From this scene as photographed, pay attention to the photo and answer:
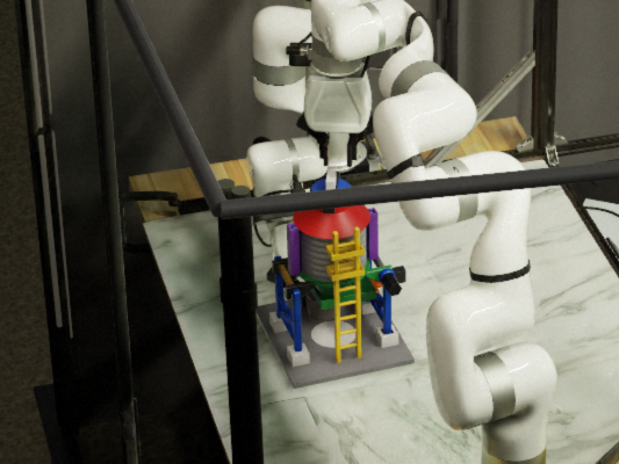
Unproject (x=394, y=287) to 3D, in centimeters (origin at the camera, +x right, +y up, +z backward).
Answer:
(13.8, -9.0, -404.4)

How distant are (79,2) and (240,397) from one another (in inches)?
69.61

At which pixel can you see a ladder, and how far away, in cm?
(357,292), 404.0 cm

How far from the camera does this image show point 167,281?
4336mm

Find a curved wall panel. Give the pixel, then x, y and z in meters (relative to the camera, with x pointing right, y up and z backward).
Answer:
(318, 252), at (0.015, -0.033, -4.019)

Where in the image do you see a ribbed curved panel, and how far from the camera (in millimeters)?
[294,259], 4048 millimeters

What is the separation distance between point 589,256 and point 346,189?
1564 millimetres

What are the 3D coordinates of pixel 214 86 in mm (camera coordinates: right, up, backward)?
(-186, 285, -4842)

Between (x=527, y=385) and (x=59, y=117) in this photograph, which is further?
(x=59, y=117)

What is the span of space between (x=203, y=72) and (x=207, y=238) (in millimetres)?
496

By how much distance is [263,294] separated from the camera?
4.30 metres

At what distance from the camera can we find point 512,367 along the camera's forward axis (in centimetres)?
356.7

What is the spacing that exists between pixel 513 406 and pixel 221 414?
2.062 feet

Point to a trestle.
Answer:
(387, 303)

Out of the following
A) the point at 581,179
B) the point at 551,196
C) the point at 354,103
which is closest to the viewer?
the point at 581,179

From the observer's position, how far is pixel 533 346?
3603 millimetres

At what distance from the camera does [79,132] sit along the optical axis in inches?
190.20

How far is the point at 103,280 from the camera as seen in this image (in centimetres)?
503.5

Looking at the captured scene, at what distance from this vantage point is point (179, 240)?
443.9 centimetres

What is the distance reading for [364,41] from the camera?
147.35 inches

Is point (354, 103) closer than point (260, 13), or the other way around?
point (354, 103)
